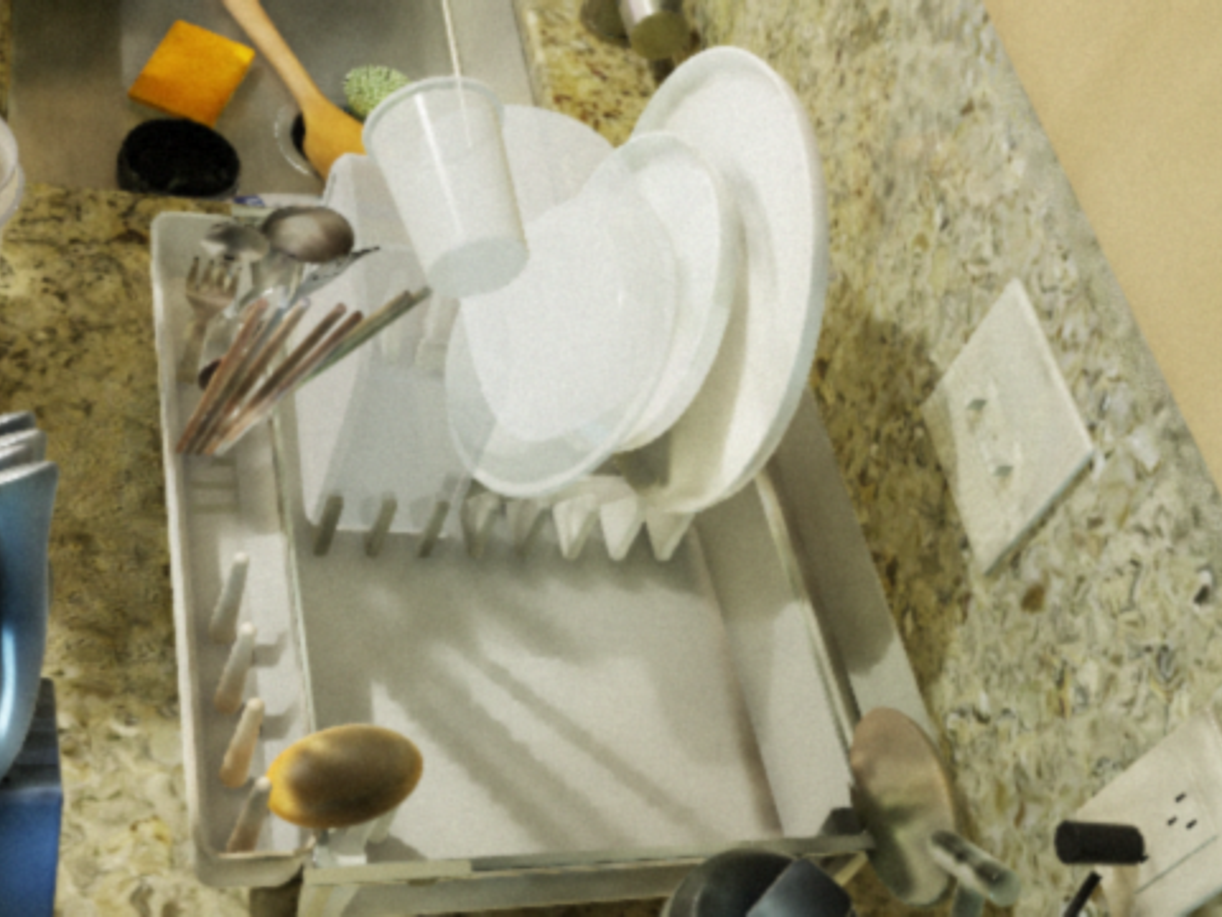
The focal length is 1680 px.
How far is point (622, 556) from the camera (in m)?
1.008
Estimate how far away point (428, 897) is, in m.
0.808
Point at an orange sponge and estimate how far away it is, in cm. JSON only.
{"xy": [174, 87], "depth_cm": 138.4}
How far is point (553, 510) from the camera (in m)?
1.017
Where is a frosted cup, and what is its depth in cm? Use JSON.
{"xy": [441, 166], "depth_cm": 84.4}
